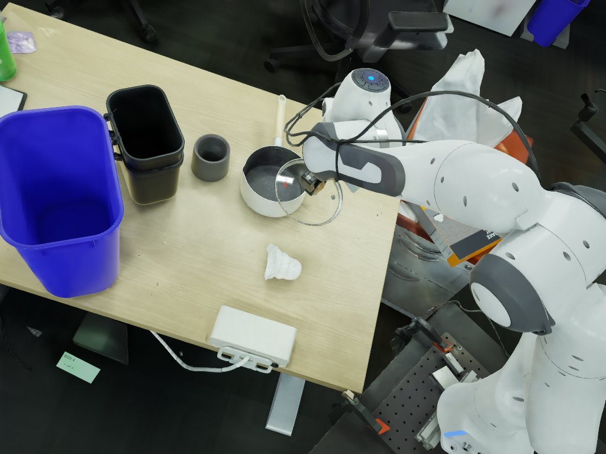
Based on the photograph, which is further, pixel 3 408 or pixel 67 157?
pixel 3 408

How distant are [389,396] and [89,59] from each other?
1.14 m

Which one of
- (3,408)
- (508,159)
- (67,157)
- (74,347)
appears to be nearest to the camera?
(508,159)

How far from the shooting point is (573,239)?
0.70 metres

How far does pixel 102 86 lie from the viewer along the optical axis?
1516 mm

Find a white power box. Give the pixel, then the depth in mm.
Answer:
(247,329), 1234 mm

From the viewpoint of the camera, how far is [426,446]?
4.120ft

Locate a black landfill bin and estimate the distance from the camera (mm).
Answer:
[148,183], 1281 mm

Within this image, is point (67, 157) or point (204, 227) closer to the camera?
point (67, 157)

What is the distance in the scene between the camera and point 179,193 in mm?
1417

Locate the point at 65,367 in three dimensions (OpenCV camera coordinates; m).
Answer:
(-0.761, 0.453, 1.881)

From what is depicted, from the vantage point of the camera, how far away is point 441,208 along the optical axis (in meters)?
0.80

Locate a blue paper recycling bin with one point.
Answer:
(41,205)

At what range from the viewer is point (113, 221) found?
48.23 inches

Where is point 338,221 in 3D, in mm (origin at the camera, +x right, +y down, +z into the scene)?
(89, -13, 1474)

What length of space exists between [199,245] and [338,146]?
55.8cm

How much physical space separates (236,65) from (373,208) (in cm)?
138.8

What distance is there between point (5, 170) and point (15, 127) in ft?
0.27

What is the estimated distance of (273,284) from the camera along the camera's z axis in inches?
53.46

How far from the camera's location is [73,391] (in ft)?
6.08
